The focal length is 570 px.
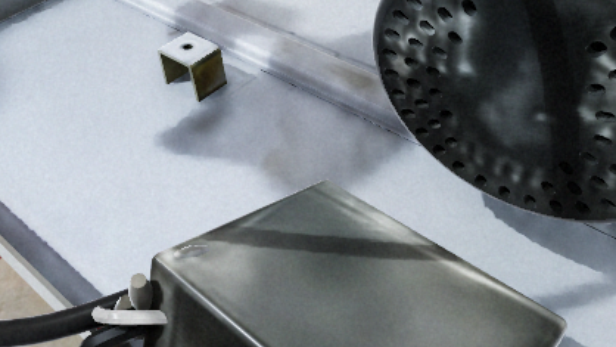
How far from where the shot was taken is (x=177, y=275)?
13.5cm

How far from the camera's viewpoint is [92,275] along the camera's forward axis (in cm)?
21.4

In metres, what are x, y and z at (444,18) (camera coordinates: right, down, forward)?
(0.037, -0.043, 0.156)

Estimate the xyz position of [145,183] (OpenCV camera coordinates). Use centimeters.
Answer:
(-7.2, 0.5, 24.7)

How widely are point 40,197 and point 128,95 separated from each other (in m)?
0.075

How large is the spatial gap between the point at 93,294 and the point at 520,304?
0.148 meters

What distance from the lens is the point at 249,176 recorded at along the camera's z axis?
0.814 ft

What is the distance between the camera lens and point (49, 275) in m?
0.214

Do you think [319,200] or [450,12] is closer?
[450,12]

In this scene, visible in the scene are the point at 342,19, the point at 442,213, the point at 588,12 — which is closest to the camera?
the point at 588,12

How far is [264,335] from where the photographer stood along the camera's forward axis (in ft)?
0.403

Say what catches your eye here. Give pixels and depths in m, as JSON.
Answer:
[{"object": "black switch box", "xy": [243, 310], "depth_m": 0.128}]

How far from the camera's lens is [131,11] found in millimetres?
356

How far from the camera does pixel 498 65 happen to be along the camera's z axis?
15.3 centimetres

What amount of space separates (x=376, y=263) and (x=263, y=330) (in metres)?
0.043

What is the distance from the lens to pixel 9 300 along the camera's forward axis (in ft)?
4.479

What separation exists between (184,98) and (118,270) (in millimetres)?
107

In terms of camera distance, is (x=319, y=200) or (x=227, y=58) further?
(x=227, y=58)
